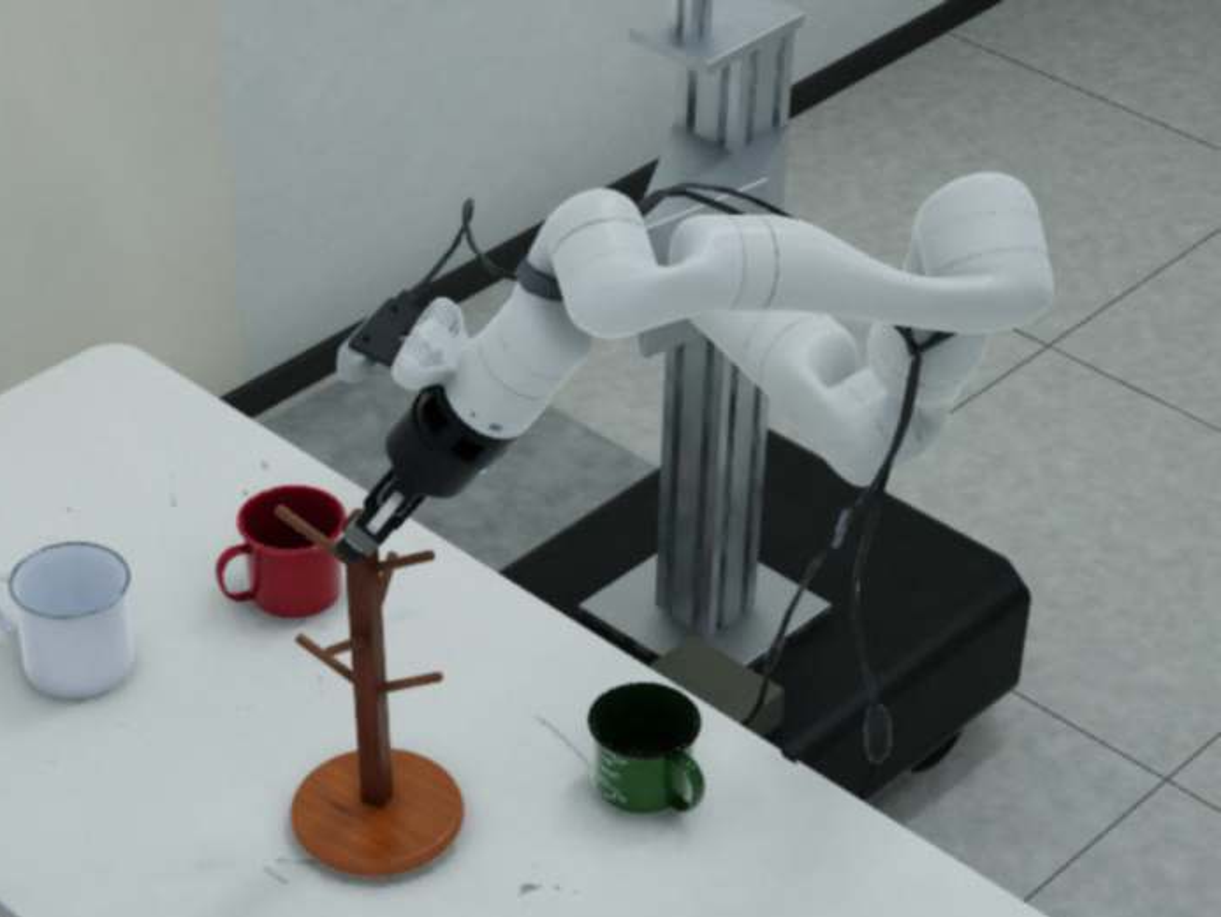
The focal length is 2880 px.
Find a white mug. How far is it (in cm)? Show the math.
Location: (88, 646)
Endpoints: (37, 550), (111, 686)
Apparent size = sqrt((111 - 37)**2 + (686 - 550)**2) = 155 px
Real size ~ 14.0 cm
Distance from the camera = focal length * real size / apparent size = 2880 * 14.0 / 155 = 260.1 cm
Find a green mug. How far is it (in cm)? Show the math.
Location: (657, 724)
Endpoints: (642, 682), (649, 814)
Apparent size = sqrt((649 - 642)**2 + (814 - 682)**2) = 132 px
Real size ~ 11.5 cm
Distance from the camera = focal length * real size / apparent size = 2880 * 11.5 / 132 = 250.9 cm
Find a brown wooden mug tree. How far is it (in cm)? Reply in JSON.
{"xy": [379, 814], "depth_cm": 244.7}
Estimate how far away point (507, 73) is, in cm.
399.4
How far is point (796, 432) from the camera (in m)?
3.884
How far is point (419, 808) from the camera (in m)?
2.452
